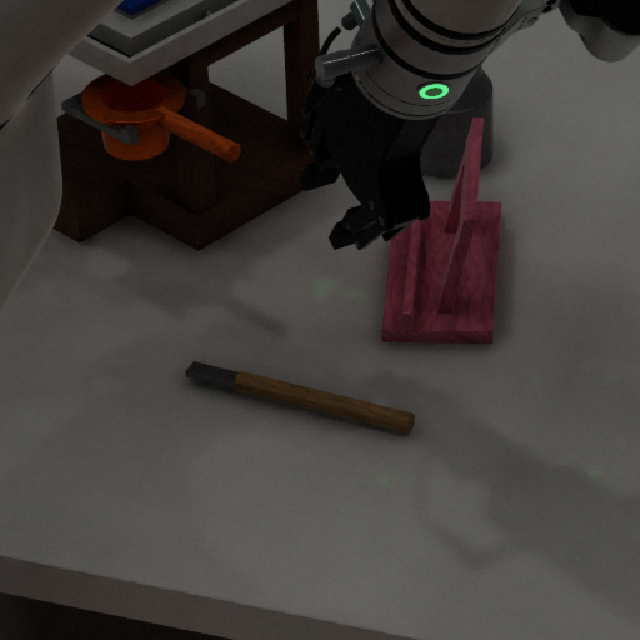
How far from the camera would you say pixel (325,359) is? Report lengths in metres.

It's about 1.89 meters away.

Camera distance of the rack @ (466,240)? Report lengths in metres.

The rack @ (466,240) sits about 1.87 meters away.

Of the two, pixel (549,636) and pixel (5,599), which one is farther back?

It's pixel (5,599).

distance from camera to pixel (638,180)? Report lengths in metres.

Roughly 2.02 meters from the viewpoint.

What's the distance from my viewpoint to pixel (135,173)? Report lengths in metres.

Estimated at 2.00 meters.

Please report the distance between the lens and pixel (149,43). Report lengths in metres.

Depth: 1.90 meters.

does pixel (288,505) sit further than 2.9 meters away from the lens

No.

